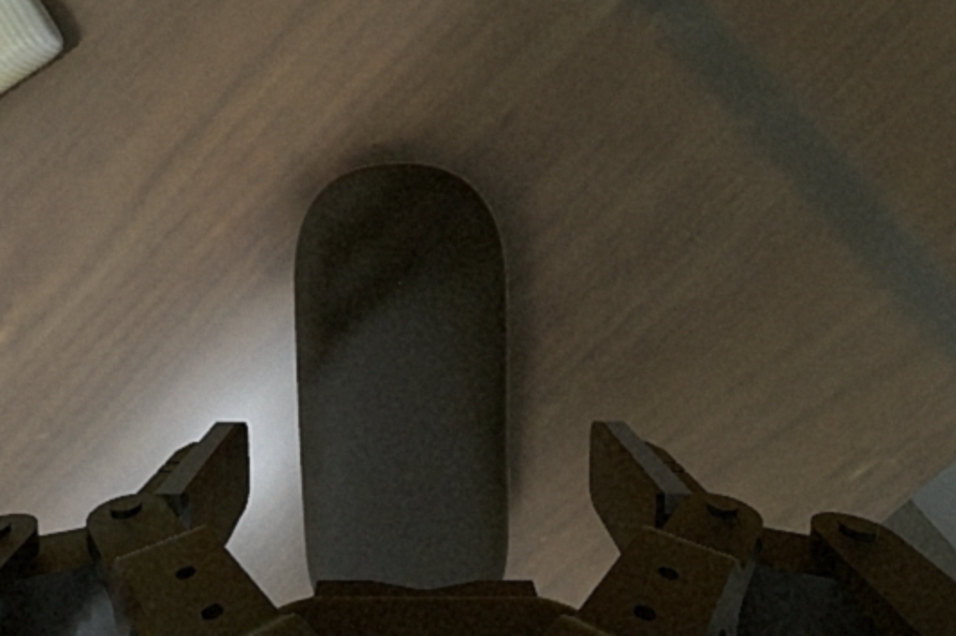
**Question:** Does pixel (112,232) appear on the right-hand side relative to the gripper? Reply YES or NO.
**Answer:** NO

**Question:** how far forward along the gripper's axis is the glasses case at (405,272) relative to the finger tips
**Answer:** 27 mm more.

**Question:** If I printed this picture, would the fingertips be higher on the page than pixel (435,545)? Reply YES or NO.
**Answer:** YES.

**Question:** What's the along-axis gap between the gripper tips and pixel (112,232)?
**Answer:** I'd say 60 mm.

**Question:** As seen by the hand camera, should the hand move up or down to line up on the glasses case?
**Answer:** In the picture, up.

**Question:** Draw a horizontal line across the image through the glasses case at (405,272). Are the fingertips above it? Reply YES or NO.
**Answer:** NO.

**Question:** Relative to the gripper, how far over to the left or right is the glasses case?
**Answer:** About 4 mm to the left.

